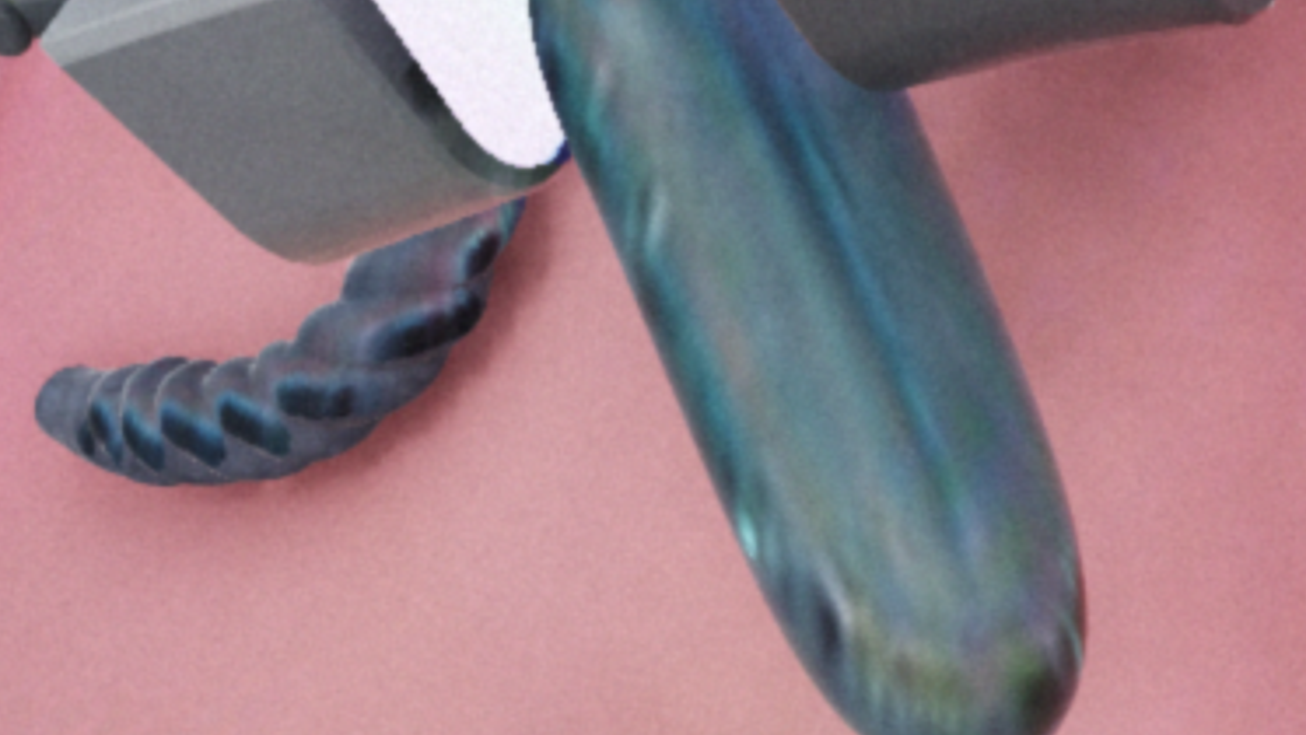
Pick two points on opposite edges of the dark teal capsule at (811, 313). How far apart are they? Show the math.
Physical span ≈ 2.4 cm
Opposite edges: (665, 375), (976, 245)
Span in pixels = √((976 − 665)² + (375 − 245)²) = 337 px
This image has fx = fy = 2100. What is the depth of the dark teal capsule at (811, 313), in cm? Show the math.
Depth = focal length × physical span / span in pixels = 2100 × 2.4 / 337 = 15.0 cm
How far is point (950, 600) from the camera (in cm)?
14.3
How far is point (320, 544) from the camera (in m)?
0.257
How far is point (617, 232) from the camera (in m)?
0.154
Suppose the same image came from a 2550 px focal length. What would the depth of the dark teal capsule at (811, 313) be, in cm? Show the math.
Depth = focal length × physical span / span in pixels = 2550 × 2.4 / 337 = 18.2 cm
